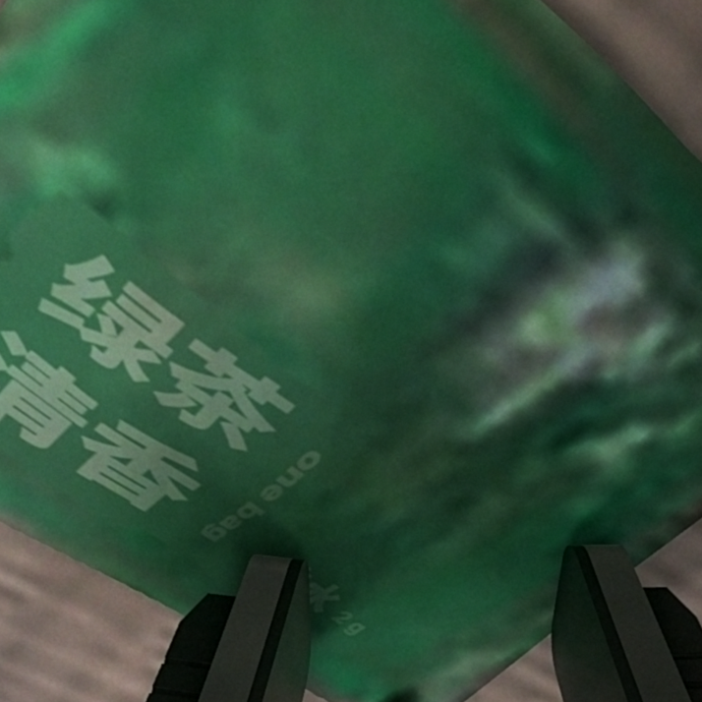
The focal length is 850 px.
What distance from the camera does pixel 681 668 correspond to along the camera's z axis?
0.097 metres

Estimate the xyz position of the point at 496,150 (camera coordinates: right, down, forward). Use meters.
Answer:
(0.015, -0.020, 0.087)

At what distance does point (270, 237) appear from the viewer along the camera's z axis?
8.8 centimetres

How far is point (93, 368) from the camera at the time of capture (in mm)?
97

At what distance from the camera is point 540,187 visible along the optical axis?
89 millimetres

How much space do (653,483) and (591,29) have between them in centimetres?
5.6

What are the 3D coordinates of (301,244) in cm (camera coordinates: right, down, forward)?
(-0.5, -1.1, 8.8)

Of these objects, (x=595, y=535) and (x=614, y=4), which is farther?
(x=595, y=535)

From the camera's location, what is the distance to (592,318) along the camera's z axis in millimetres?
95

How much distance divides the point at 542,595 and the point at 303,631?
0.034 meters

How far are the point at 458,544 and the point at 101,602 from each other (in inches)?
2.07

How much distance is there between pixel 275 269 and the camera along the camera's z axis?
3.53 inches

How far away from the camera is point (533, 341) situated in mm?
95

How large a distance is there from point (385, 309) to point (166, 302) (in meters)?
0.024

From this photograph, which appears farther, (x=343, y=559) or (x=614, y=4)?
(x=343, y=559)

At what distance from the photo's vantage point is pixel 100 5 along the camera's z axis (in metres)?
0.081

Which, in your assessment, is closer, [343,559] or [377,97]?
[377,97]

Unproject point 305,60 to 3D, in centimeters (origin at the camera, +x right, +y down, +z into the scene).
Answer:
(-0.4, -2.8, 8.2)

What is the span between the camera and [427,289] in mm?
91

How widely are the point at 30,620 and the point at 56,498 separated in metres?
0.027
